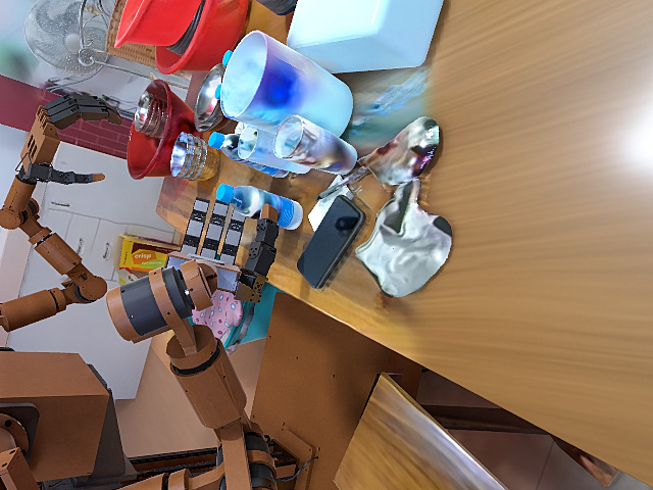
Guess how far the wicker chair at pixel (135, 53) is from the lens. roughly 189.6 cm
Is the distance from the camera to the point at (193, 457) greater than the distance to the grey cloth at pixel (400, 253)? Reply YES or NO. YES
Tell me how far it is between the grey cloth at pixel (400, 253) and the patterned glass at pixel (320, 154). roughly 21.1 cm
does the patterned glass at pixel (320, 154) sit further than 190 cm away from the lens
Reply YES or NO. NO
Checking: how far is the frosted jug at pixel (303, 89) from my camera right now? roughly 75.6 cm
